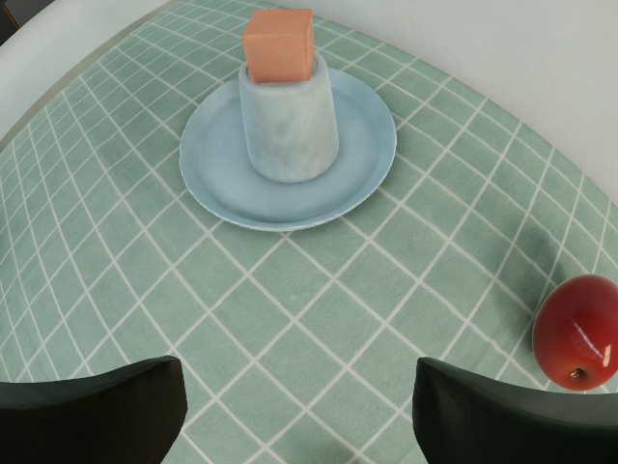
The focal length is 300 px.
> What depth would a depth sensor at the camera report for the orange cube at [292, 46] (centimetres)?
about 13.9 centimeters
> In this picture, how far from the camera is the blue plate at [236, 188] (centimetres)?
about 23.2 centimeters
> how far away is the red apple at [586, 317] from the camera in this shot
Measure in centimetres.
about 11.8 centimeters
